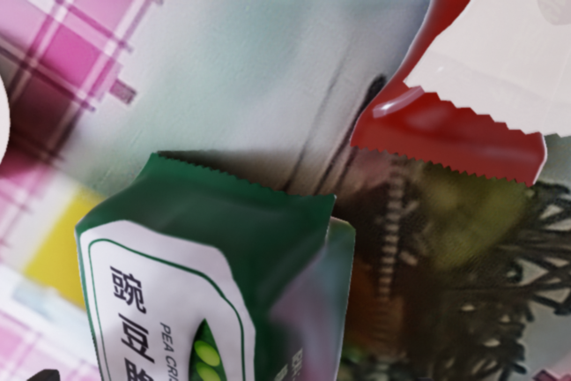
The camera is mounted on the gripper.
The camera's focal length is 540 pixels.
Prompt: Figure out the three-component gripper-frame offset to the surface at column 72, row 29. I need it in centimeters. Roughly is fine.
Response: Left: 3 cm, up: 7 cm, forward: 2 cm

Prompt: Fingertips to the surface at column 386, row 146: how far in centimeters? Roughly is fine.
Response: 6 cm

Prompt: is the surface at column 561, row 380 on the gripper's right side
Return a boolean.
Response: True

